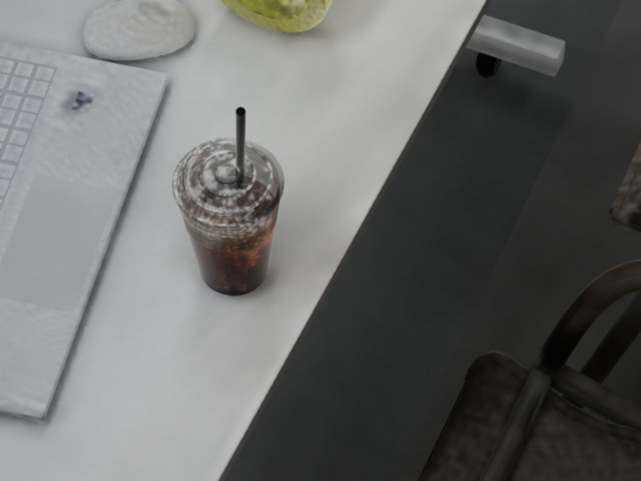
- hey which is further back, the iced coffee at (x=237, y=231) or the spot at (x=461, y=392)
A) the spot at (x=461, y=392) B) the iced coffee at (x=237, y=231)
- A
- Can you tell how far the drinking straw at (x=239, y=160) is from the camera?
A) 6.3 feet B) 3.1 feet C) 4.4 feet
- A
- Which is nearer to the camera, would you say: the spot at (x=469, y=147) or the white mouse at (x=122, y=30)?
A) the white mouse at (x=122, y=30) B) the spot at (x=469, y=147)
- A
- Which is the closer of the two, the spot at (x=608, y=73) or the spot at (x=328, y=123)?
A) the spot at (x=328, y=123) B) the spot at (x=608, y=73)
- A
- Out of the spot at (x=447, y=218) and the spot at (x=73, y=260), which one is the farther away?
A) the spot at (x=73, y=260) B) the spot at (x=447, y=218)
- B
- What's the depth to the spot at (x=254, y=17)?
A) 7.1 feet B) 10.5 feet
- A
- Q: distance between the drinking straw at (x=239, y=160) and the white mouse at (x=122, y=30)?
A) 0.6 feet B) 0.4 feet C) 0.9 feet
- C
